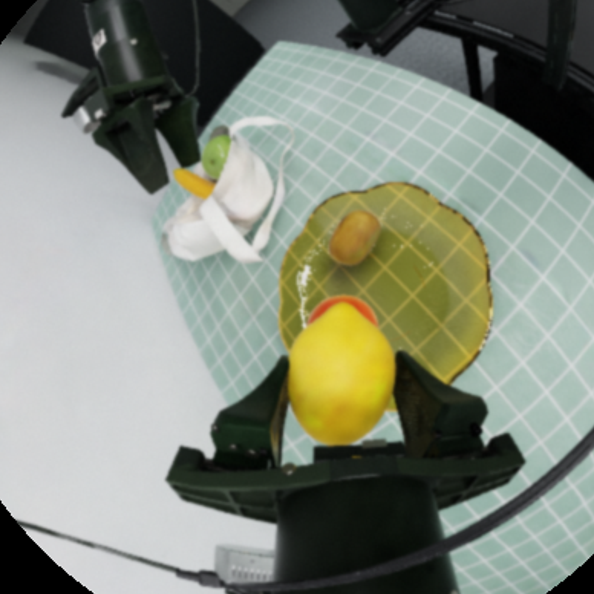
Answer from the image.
What's the camera depth reading for the yellow lemon near [352, 349]?
a) 129 millimeters b) 195 millimeters
a) 129 millimeters
Where along the depth axis is the brown kiwi fruit near [346, 245], counting from the camera?
a) 274 millimeters b) 1206 millimeters c) 575 millimeters d) 131 millimeters
a) 274 millimeters
checking depth order, the spot at [290, 75] or the spot at [409, 516] nearer the camera?
a) the spot at [409, 516] b) the spot at [290, 75]
a) the spot at [409, 516]
Could you estimate how far the spot at [438, 403] is from the camera?
a) 92 millimeters b) 151 millimeters
a) 92 millimeters
So how much further back is the spot at [588, 381] than the spot at [409, 486], then?
a) 41 millimeters b) 89 millimeters c) 61 millimeters
b) 89 millimeters
Is the camera closer to the spot at [135, 48] than to the spot at [591, 300]?
a) No b) Yes
b) Yes
Quick check: how far is the brown kiwi fruit near [346, 245] from the yellow lemon near [352, 349]?
a) 40 millimeters b) 104 millimeters c) 168 millimeters d) 65 millimeters
c) 168 millimeters
